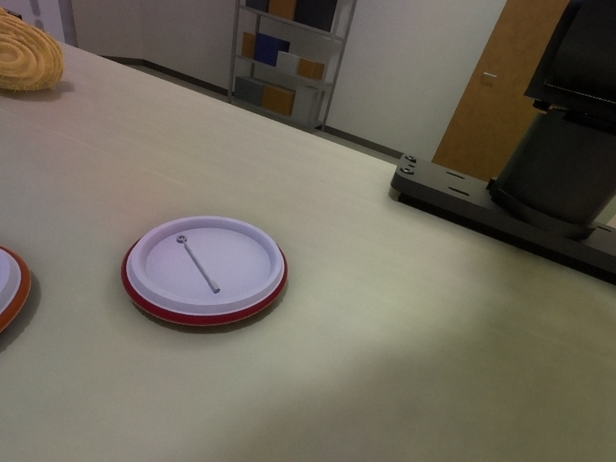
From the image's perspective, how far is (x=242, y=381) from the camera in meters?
0.074

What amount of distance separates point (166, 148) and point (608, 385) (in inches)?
9.24

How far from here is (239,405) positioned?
7.0 centimetres

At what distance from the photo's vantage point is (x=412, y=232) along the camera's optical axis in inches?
6.40

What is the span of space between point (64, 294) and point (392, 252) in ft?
0.398

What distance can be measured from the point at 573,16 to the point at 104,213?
0.760 ft

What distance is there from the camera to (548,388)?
0.091 m

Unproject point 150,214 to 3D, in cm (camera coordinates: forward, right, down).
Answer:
(12.2, -6.3, -0.7)

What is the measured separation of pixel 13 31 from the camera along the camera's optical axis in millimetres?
186

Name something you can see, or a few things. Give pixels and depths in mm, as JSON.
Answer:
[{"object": "round brooch", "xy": [232, 287], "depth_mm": 92}]

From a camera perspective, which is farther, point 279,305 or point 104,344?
point 279,305

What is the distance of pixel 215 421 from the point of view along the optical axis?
0.216ft

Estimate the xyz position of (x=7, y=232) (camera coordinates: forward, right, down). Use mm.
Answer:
(99, -93, 0)

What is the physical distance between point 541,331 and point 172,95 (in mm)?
325

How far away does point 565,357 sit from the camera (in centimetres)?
10.5

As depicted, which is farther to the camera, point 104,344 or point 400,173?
point 400,173

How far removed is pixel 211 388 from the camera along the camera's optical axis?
0.234 ft
